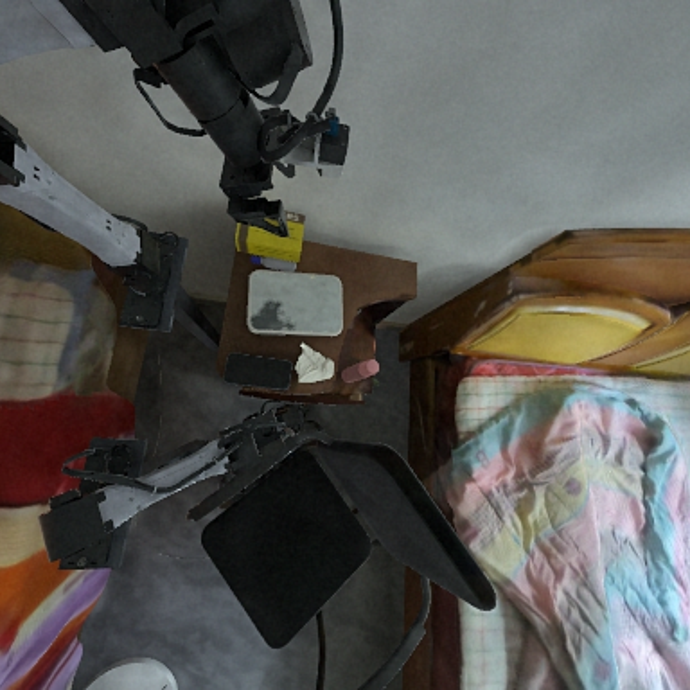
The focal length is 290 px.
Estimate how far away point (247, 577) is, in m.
0.853
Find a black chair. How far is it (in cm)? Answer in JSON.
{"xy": [293, 529], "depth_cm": 92.0}
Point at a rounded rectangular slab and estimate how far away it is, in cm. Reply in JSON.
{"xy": [295, 313], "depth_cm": 69.4}
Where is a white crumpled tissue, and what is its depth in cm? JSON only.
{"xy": [306, 369], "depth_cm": 68.6}
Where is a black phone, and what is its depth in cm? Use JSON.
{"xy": [265, 376], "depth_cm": 65.6}
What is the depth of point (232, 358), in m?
0.648
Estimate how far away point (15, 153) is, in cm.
31.0
